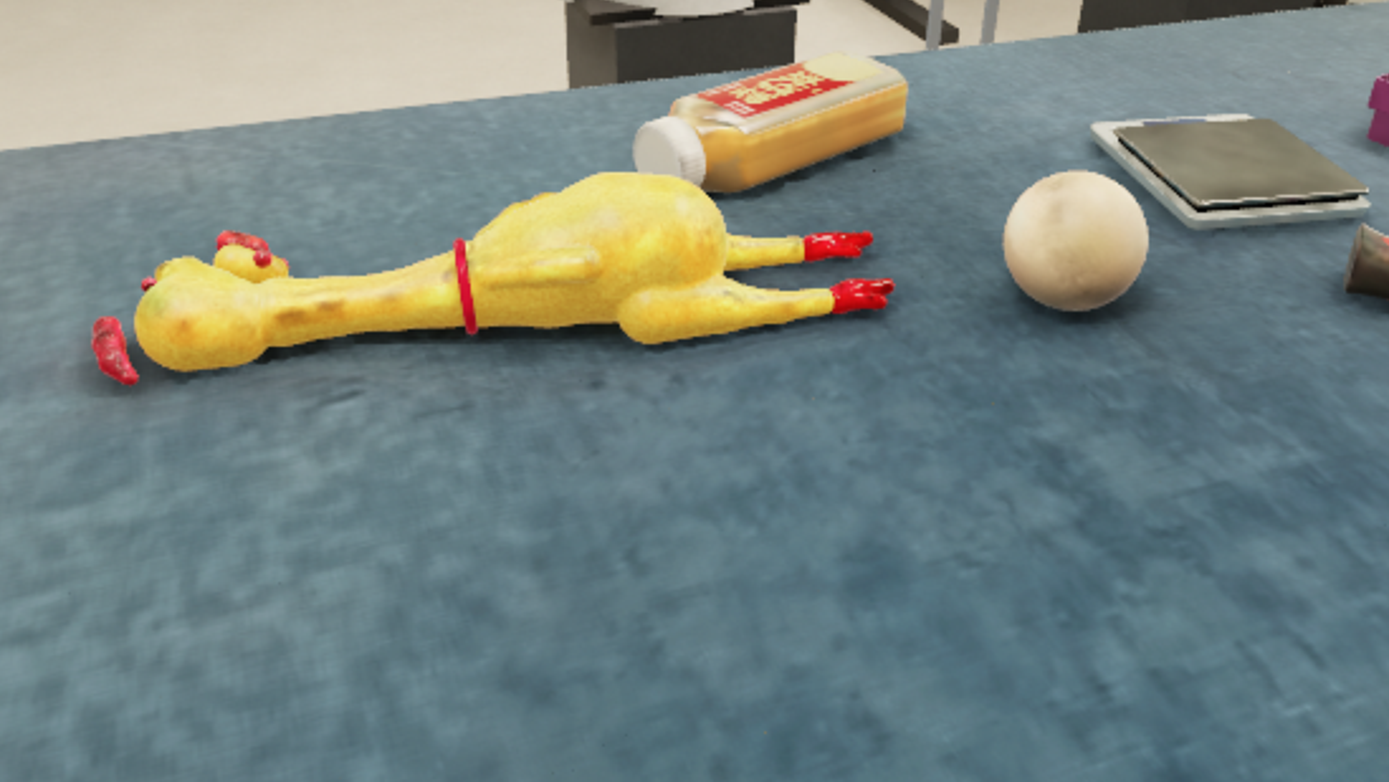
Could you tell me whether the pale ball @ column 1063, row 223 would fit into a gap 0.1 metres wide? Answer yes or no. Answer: Yes
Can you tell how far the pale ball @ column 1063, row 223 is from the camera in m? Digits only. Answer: 0.556
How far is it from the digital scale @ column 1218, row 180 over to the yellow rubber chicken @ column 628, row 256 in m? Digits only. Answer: 0.331
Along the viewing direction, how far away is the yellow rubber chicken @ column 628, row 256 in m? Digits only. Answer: 0.535
